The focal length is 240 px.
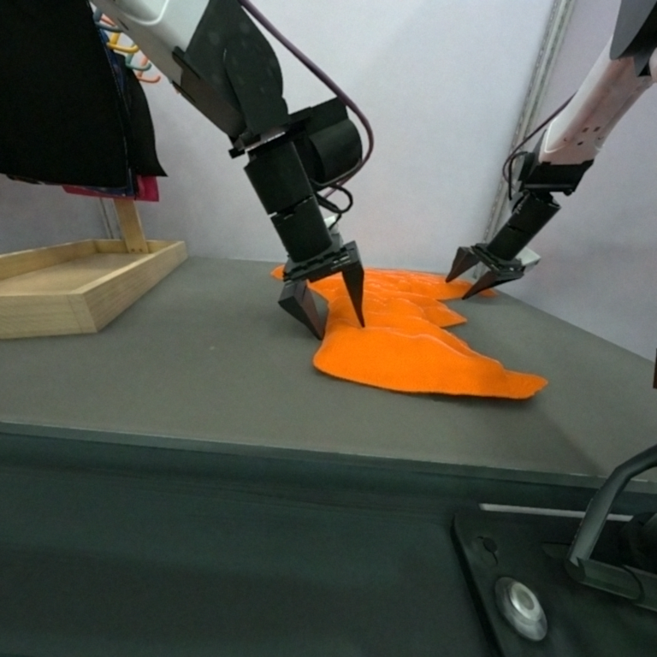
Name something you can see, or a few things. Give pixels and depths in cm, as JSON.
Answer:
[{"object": "wooden clothes rack", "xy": [91, 281], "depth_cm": 45.1}]

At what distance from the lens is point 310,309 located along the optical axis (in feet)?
1.01

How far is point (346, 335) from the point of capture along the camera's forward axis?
0.909ft

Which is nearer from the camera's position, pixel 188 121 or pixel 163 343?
pixel 163 343

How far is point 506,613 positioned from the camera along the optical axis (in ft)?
0.29

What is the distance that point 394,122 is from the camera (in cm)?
64.4

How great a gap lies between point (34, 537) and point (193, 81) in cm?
30.1

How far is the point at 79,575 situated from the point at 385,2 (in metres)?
1.00

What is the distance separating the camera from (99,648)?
84mm

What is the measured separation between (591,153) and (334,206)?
0.36 m

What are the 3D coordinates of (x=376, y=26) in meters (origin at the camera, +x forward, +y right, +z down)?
(0.570, 0.115, -0.719)

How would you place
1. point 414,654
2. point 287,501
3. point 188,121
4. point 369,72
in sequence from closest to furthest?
point 414,654 → point 287,501 → point 369,72 → point 188,121

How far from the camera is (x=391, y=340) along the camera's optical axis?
27.9 centimetres

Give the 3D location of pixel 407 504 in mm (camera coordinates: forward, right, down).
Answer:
(133, 44, 98)

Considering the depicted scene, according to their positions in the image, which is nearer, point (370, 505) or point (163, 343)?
point (370, 505)

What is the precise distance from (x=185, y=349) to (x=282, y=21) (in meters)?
0.82

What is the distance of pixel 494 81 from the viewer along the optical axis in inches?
23.72

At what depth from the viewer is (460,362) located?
231 mm
